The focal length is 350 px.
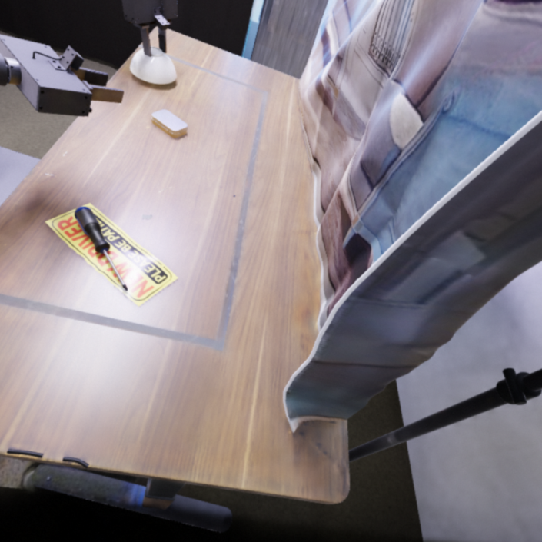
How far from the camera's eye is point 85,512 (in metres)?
1.130

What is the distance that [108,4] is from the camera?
92.66 inches

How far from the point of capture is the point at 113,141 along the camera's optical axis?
0.915 meters

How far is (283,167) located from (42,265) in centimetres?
69.1

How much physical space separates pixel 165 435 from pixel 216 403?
0.094m

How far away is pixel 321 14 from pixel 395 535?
2.917 m

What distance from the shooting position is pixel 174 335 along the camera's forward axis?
65.5cm

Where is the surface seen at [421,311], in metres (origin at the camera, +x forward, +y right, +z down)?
(0.360, 0.154, 0.042)

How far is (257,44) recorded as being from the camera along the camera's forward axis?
8.303 ft

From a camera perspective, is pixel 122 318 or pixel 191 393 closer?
pixel 191 393

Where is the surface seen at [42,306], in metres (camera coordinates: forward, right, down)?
(0.615, -0.397, 0.062)

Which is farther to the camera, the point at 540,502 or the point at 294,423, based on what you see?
the point at 540,502

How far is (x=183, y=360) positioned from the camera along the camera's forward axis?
0.633 meters

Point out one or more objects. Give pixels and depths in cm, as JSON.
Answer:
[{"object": "white bowl", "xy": [158, 67], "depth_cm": 108.3}, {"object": "flat grey box", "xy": [162, 115], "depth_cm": 100.5}, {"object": "screwdriver", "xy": [91, 222], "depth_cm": 70.5}]

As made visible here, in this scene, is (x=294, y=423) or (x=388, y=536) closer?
(x=294, y=423)

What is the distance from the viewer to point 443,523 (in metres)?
1.306

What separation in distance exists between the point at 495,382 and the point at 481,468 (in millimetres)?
302

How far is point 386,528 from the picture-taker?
53.65 inches
